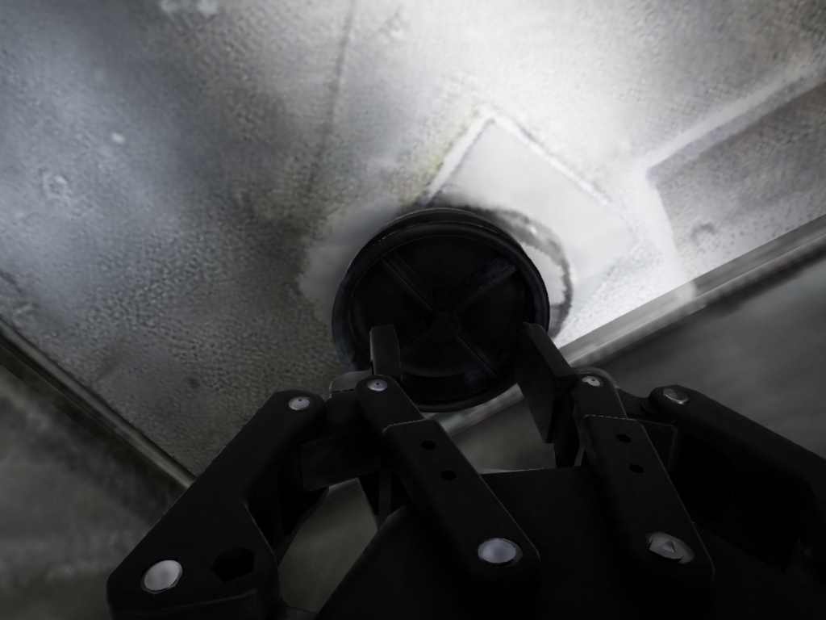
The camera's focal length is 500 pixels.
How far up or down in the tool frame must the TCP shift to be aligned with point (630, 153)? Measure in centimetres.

The gripper should go 5.9 centimetres up.

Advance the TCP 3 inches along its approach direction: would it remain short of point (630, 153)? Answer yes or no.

no

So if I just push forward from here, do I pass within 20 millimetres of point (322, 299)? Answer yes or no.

no

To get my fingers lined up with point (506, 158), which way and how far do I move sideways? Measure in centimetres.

Around 2.7 centimetres right.

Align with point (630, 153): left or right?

Point (630, 153)? right.

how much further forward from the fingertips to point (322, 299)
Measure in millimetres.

I'd say 52 millimetres.

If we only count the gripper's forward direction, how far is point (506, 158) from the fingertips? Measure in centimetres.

4.6 centimetres.

